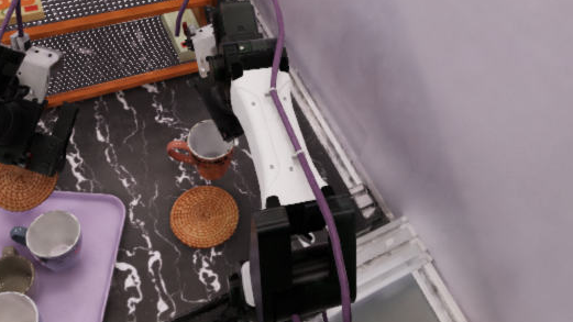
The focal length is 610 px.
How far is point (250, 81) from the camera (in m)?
0.65
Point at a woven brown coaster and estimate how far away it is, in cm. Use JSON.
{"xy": [194, 214], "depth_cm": 99.0}
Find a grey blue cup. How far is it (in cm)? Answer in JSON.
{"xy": [54, 237], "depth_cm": 90.8}
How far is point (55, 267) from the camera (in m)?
0.87
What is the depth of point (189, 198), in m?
1.00
